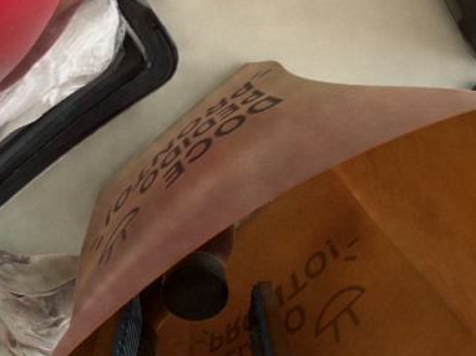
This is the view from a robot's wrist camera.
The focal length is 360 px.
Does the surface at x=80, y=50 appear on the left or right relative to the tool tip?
left
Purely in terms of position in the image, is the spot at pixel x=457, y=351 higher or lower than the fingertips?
lower
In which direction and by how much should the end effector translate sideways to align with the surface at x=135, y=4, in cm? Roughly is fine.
left 4 centimeters
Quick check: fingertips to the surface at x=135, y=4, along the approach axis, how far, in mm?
around 124 millimeters
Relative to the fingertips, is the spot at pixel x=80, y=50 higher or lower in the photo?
higher
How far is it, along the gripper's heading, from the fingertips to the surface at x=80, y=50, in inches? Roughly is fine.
around 4 inches
